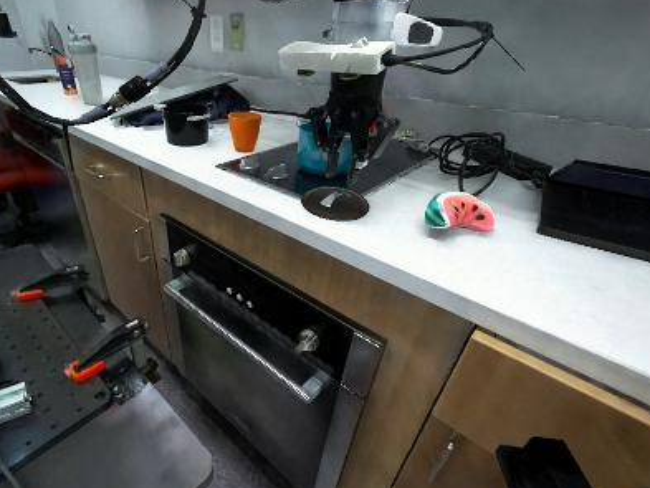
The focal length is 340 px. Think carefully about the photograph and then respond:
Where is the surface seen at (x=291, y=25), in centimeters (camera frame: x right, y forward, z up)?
(-12.5, 110.1, 68.4)

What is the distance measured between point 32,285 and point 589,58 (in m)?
1.104

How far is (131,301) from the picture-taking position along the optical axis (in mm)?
1160

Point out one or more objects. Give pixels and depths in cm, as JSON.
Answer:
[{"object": "shaker bottle", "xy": [83, 55], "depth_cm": 102.3}, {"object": "flat rectangular board", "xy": [148, 106], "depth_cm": 89.1}, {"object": "black pot", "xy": [192, 128], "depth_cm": 77.0}, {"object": "oven door", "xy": [219, 351], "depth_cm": 82.4}]

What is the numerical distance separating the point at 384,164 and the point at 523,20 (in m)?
0.406

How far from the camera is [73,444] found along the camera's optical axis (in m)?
0.309

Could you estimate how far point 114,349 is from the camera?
0.391 metres

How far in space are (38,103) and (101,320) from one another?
3.518 feet

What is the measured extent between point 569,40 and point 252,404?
1.033 metres

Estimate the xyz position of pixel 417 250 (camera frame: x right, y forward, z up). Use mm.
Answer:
(112, 501, -11)

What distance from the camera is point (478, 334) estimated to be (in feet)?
1.416

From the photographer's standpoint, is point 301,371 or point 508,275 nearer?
point 508,275

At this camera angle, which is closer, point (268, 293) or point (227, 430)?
point (268, 293)

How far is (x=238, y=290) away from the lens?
2.207 ft

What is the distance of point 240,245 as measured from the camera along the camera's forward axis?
25.93 inches

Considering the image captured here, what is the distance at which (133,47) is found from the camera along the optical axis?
1.563m

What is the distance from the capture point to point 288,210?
557 millimetres

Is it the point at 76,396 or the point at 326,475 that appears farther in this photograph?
the point at 326,475
